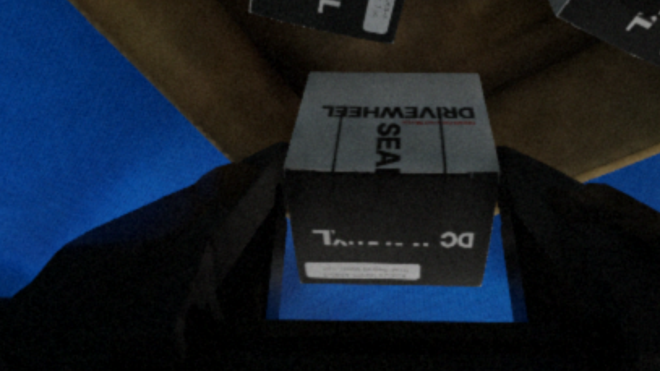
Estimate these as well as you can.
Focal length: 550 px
Prompt: Nearer to camera: the box located at (420, 201), or pixel (36, 337)?
Response: Pixel (36, 337)

Prompt: Tell me whether pixel (25, 99) is closer to the camera than pixel (357, 153). Yes or no?
Response: No

Prompt: Please report the distance between the lens and pixel (420, 222). Measure in cm. A rough figure will do. Spell it out.
Response: Sixteen centimetres

Prompt: From where this photo was taken, how far away is pixel (172, 62)? Measure in cm. A rough figure will do. Spell it out.
Response: Nineteen centimetres

Prompt: What's the distance between pixel (36, 337) and pixel (375, 161)? Measure in cm. A rough figure will do. Spell it out.
Response: Nine centimetres

Prompt: Tell me the distance between the camera and pixel (271, 237). Measure in cm. A rough figure will do. Spell it out.
Response: Fourteen centimetres

Prompt: I'd like the distance from the camera to pixel (375, 161). Measure in cm. A rough figure will do. Spell it out.
Response: Fifteen centimetres

